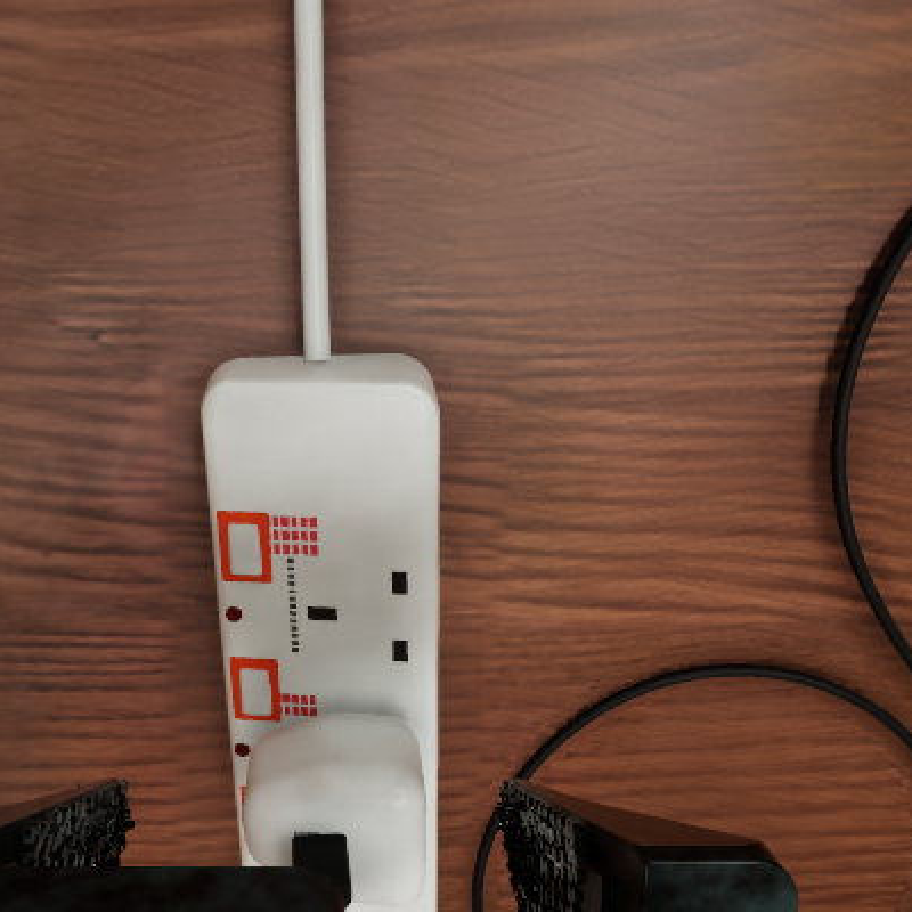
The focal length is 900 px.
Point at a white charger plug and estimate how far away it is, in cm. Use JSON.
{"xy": [356, 778], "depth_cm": 23.4}
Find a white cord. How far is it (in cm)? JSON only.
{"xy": [311, 277], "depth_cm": 23.8}
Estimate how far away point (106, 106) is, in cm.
23.5
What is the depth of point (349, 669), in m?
0.260
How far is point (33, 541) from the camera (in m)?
0.277
